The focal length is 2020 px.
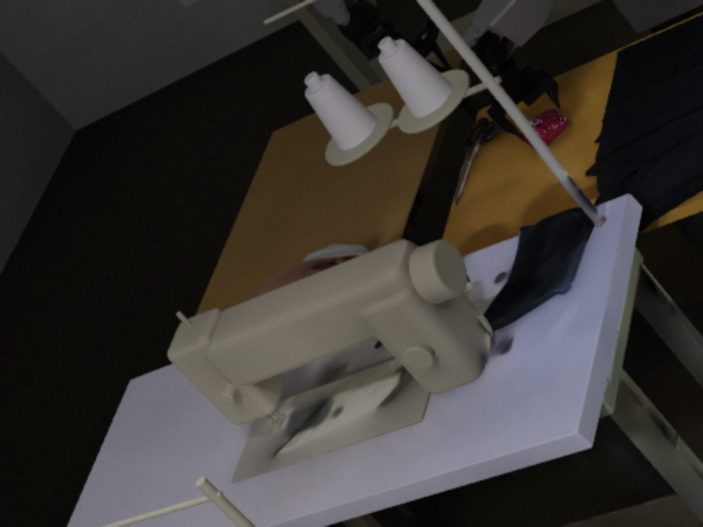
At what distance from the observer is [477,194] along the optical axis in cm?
393.4

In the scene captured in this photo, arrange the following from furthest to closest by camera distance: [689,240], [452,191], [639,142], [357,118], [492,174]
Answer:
1. [452,191]
2. [689,240]
3. [492,174]
4. [639,142]
5. [357,118]

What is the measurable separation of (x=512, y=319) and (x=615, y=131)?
0.570 m

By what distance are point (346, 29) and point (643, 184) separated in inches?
31.21

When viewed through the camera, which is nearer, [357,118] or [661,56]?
[357,118]

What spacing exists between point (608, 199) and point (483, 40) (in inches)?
15.23

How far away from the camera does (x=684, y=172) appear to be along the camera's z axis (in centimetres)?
345.5

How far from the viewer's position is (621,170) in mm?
3632

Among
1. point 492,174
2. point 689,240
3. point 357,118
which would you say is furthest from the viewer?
point 689,240

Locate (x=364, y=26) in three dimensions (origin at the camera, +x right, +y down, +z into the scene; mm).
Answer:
(26, -466, 3978)

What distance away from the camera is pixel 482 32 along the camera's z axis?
145.86 inches

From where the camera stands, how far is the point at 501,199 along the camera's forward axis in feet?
12.656

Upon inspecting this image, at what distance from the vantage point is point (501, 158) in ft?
13.029

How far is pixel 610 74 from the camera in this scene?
3.931 metres

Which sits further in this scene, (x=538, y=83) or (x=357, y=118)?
(x=538, y=83)

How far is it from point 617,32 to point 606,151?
77.56 inches

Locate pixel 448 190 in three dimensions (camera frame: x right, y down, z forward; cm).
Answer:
(26.9, -20.4, 561.0)

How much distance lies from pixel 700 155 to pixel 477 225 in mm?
542

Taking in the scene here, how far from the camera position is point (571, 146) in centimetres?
383.1

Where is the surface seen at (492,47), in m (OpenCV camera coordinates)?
(0.258, -0.397, 3.712)

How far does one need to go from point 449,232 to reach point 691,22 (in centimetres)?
61.2

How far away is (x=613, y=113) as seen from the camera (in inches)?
150.10

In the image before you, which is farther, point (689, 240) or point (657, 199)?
point (689, 240)
